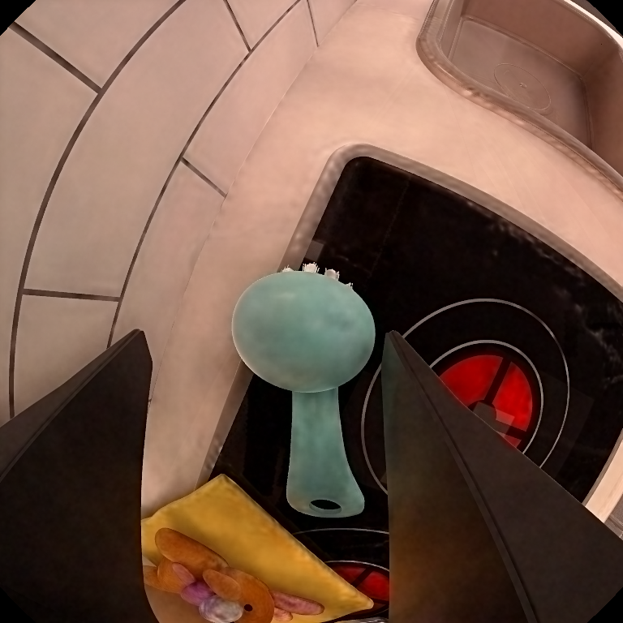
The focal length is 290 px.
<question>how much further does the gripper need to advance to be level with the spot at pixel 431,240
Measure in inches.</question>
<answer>1.4 inches</answer>
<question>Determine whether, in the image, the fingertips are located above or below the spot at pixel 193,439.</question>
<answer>above</answer>
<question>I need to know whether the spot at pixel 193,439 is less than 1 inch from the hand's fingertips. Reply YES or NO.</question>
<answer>NO</answer>
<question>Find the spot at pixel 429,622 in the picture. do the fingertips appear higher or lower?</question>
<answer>higher</answer>
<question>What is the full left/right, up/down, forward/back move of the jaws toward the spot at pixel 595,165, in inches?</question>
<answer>6.1 inches to the right / 2.9 inches up / 1.6 inches forward</answer>
